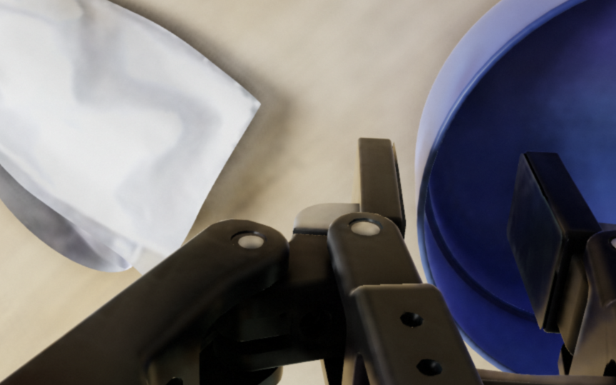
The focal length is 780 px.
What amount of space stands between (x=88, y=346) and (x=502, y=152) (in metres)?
0.145

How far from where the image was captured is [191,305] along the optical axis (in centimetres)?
10.5

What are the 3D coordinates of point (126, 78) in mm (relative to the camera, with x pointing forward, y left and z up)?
(196, 45, 28)

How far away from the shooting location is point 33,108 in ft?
0.639

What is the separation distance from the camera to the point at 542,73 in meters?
0.203

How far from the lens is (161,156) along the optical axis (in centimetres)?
20.0

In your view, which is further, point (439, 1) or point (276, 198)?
point (276, 198)

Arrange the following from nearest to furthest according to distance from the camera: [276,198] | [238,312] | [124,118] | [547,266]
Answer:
1. [238,312]
2. [547,266]
3. [124,118]
4. [276,198]

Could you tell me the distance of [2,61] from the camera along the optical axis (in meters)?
0.189

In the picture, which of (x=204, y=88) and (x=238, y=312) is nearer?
(x=238, y=312)

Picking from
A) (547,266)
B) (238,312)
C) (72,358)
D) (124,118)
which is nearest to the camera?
(72,358)

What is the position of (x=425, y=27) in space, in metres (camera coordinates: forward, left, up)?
(0.205, -0.031, 0.043)

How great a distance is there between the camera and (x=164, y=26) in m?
0.207

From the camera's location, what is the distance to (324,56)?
20.9 centimetres

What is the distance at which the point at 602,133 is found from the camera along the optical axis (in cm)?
21.0

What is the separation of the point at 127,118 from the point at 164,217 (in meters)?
0.028

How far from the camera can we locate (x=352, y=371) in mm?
105

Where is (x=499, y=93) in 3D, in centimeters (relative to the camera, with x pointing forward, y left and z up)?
(20.6, -5.0, 2.6)

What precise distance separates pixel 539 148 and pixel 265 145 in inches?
2.96

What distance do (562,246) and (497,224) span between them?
65mm

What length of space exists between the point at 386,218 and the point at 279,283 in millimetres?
21

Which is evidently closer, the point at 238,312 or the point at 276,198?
the point at 238,312
